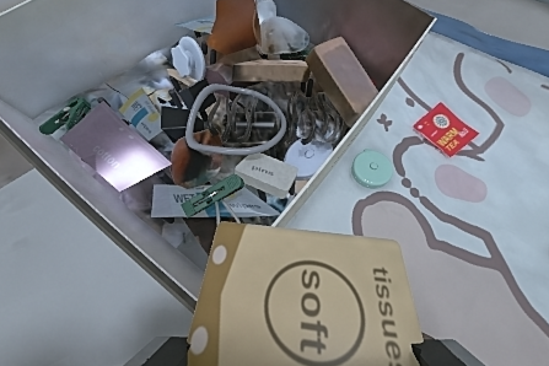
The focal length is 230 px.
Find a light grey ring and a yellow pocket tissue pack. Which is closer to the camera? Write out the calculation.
Light grey ring: at (264, 98), depth ≈ 23.0 cm
Yellow pocket tissue pack: at (254, 328), depth ≈ 7.2 cm
Compare the depths: 7.2 < 23.0
Answer: yellow pocket tissue pack
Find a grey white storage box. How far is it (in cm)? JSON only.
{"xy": [119, 20], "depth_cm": 24.4}
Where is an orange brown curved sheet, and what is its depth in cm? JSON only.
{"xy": [230, 26], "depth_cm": 25.1}
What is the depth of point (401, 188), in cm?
28.5
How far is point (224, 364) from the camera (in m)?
0.067
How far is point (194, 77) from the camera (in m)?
0.267
